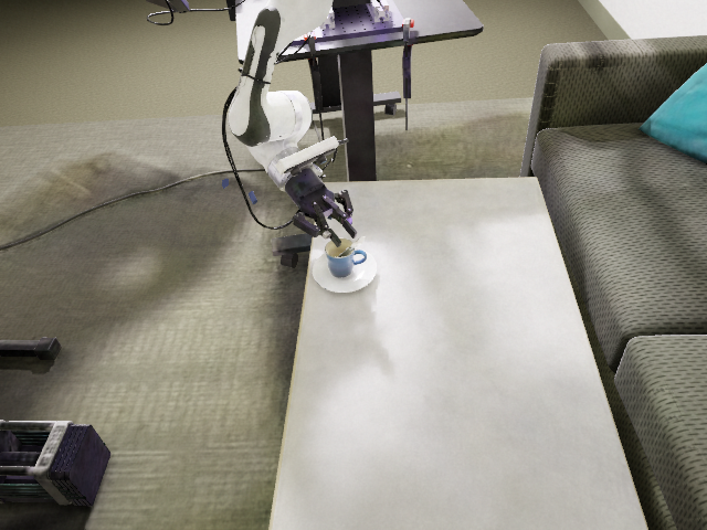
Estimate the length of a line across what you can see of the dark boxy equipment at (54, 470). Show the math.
Physical size ≈ 18.7 cm
Endpoints: (54, 502), (55, 421)
Size in the image = √((55 - 54)² + (502 - 421)²) = 81 px
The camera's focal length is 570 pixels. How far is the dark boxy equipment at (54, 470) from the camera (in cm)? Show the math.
Depth = focal length · physical size / size in the image = 570 · 18.7 / 81 = 131.6 cm
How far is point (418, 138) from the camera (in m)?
2.455
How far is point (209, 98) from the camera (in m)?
2.838
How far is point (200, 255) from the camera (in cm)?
199.7
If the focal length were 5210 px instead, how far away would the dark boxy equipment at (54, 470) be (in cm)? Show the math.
Depth = focal length · physical size / size in the image = 5210 · 18.7 / 81 = 1202.8 cm
